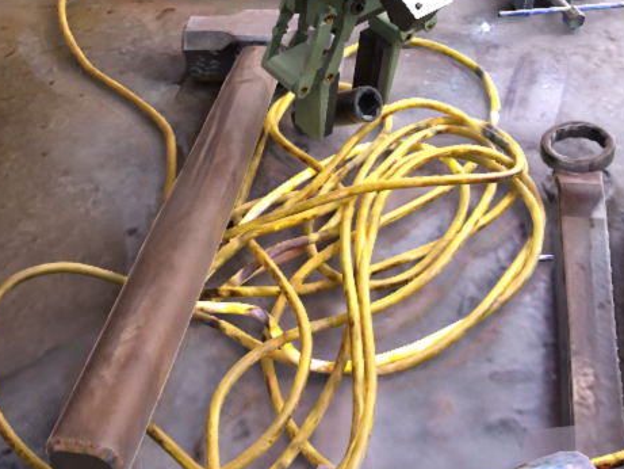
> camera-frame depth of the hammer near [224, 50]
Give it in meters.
0.652 m
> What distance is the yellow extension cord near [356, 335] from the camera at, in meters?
0.469 m
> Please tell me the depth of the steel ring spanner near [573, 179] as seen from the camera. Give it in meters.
0.559 m
